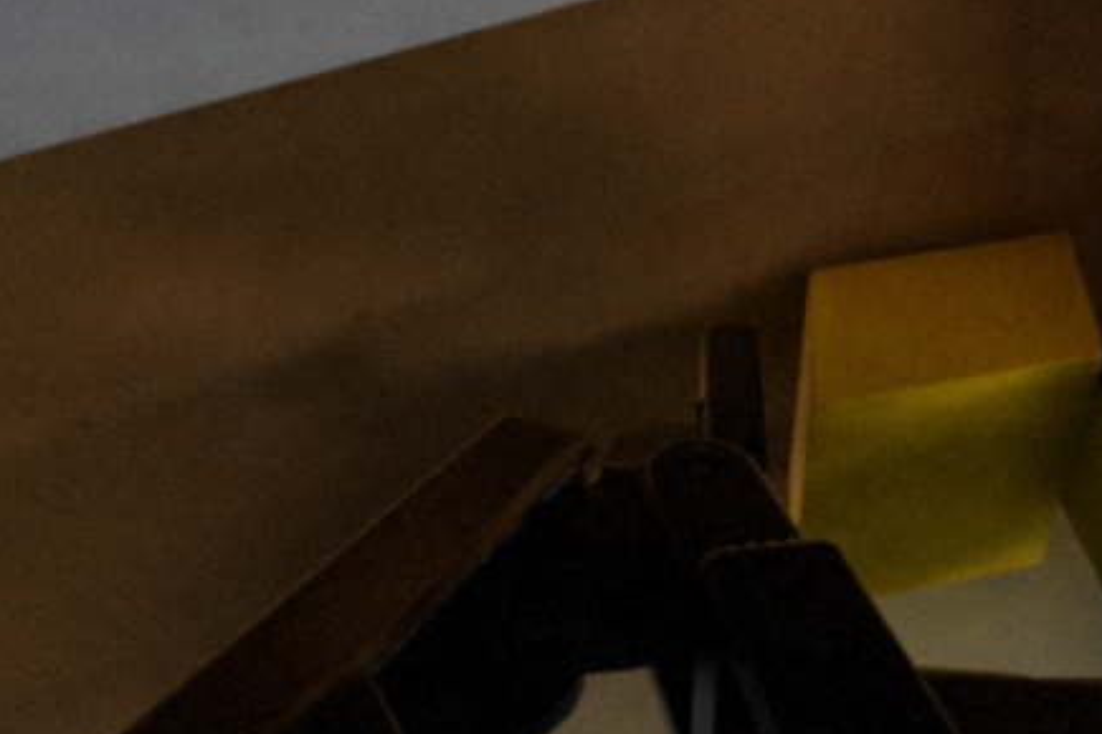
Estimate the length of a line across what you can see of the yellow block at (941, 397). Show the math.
Actual size: about 4.7 cm
Endpoints: (919, 253), (970, 577)
Size in pixels = sqrt((970 - 919)^2 + (577 - 253)^2) = 328 px
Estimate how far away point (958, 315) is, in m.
0.155
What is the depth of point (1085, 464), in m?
0.153
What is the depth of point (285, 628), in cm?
9.1
